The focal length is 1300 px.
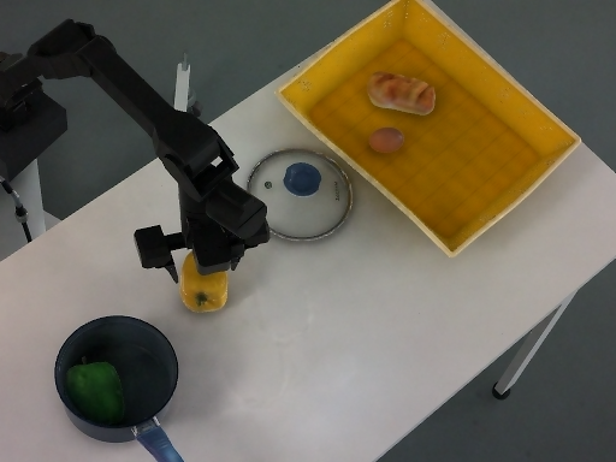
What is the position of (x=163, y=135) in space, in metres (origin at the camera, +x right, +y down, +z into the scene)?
(-0.189, -0.125, 1.700)

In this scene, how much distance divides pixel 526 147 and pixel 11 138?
853 mm

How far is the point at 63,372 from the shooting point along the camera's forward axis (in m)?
1.878

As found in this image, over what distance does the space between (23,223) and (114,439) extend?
24.55 inches

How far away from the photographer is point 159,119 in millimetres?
1712

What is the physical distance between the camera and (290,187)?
6.735 feet

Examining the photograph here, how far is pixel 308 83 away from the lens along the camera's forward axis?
2.161 metres

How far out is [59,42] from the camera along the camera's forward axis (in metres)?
1.779

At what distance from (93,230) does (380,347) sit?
1.589ft

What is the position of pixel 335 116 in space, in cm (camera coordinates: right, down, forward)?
(4.5, -19.2, 217.9)

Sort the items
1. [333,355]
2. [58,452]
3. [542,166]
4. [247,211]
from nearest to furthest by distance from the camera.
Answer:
[247,211] < [58,452] < [333,355] < [542,166]

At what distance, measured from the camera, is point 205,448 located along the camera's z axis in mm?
1894

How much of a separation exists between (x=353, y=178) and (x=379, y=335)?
280 mm

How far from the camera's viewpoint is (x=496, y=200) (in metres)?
2.132

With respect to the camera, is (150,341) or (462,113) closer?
(150,341)

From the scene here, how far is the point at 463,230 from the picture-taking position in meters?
2.092

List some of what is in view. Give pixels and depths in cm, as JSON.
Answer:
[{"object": "yellow basket", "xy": [437, 170], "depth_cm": 215.1}, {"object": "clear glass lid", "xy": [325, 196], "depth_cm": 208.9}, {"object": "golden brown bread", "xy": [384, 88], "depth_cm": 216.3}, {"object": "brown egg", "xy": [390, 142], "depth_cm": 212.2}]

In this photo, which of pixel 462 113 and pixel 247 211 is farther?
pixel 462 113
